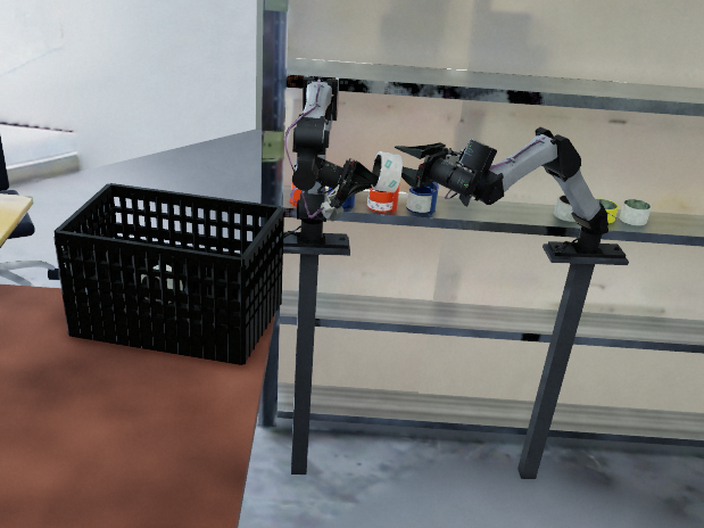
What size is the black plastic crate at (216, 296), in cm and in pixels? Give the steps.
Physical span ≈ 52.9 cm
Opposite edges: (57, 257), (281, 288)
Apparent span = sqrt((281 - 57)^2 + (288 - 257)^2) = 226 px
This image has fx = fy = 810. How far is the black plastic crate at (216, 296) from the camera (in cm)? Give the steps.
Depth = focal length * physical span / apparent span = 810 * 52.9 / 226 = 189.6 cm
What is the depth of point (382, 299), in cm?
282.7
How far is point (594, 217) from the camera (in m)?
2.23
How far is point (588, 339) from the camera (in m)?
2.71
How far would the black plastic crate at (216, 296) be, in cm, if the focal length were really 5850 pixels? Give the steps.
Depth = focal length * physical span / apparent span = 5850 * 52.9 / 226 = 1369.3 cm
